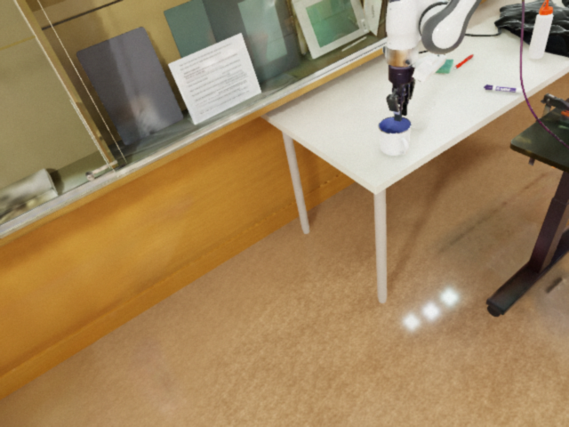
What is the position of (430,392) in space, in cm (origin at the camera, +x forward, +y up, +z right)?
(154.2, -65.2, 53.3)

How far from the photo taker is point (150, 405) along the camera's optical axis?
66.87 inches

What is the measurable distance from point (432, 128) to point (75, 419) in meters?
1.77

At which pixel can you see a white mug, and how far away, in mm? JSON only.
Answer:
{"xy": [394, 141], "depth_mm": 1284}

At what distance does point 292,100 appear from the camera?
1.69 meters

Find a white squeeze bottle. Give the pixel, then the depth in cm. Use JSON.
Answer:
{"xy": [535, 42], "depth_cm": 155.6}

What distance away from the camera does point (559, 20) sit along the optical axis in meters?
1.67

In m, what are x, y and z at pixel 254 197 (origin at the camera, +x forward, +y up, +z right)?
(2.089, 0.077, -0.147)

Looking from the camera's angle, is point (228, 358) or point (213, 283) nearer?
point (228, 358)

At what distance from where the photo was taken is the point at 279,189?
215.7 cm

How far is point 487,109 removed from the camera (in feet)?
4.65

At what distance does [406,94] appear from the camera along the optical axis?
49.90 inches

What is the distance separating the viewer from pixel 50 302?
174.6 cm

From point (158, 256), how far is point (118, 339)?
42.7 cm

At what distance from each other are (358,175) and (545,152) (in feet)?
1.62

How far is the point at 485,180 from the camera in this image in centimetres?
226.7

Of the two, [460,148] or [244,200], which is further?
[460,148]

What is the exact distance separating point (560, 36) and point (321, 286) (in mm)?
1383

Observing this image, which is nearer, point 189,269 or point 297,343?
point 297,343
